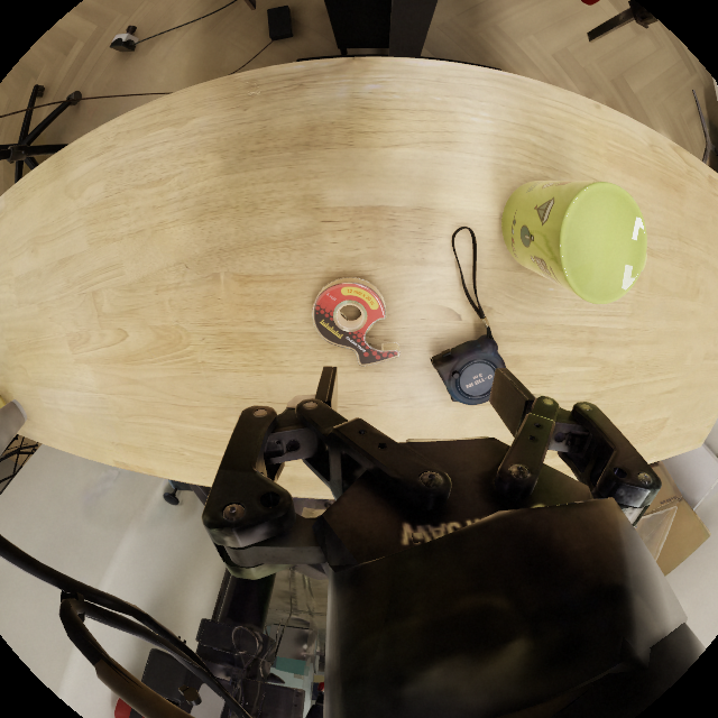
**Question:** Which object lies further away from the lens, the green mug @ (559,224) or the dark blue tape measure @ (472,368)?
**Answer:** The dark blue tape measure

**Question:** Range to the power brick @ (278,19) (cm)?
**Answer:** 50.2 cm

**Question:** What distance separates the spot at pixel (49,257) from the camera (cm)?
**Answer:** 24.9 cm

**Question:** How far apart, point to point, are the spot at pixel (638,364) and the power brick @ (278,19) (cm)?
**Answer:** 119.7 cm

